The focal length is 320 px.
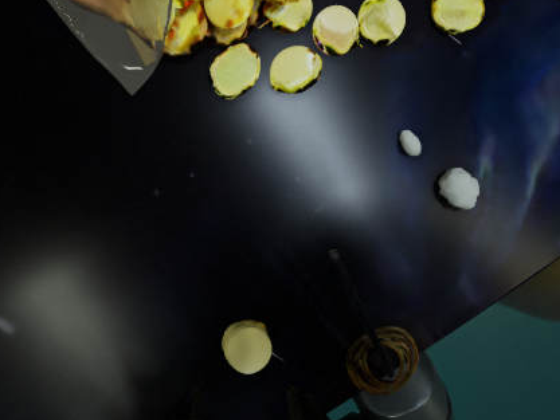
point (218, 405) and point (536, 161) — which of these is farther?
point (536, 161)

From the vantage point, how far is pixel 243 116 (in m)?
0.23

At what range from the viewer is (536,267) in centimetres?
27.4

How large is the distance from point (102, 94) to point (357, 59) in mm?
180

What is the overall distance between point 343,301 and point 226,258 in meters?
0.09

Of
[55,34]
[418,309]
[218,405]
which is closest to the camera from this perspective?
[55,34]

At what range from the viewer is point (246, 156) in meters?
0.23

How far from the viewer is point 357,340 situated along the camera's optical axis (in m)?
0.25

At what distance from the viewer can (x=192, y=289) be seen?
0.761 feet

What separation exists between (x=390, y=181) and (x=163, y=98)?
0.17m

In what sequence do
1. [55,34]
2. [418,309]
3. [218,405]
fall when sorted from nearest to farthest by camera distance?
[55,34] < [218,405] < [418,309]

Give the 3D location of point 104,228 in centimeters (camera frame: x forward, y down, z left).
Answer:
(21.8, 1.3, 13.0)

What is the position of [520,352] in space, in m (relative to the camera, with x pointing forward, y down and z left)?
(1.162, 0.456, -0.743)

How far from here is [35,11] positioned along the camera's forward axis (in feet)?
0.66

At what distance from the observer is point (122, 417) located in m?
0.23

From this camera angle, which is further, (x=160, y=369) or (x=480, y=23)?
(x=480, y=23)

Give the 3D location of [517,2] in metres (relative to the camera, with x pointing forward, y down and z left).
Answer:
(0.257, -0.142, -0.157)

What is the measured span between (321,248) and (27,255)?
216 millimetres

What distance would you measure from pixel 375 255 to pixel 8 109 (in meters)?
0.28

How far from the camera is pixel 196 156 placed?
0.23m

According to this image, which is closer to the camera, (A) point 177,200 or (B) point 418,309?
(A) point 177,200

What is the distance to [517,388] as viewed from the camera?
3.838 ft

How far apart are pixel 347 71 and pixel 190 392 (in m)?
0.22
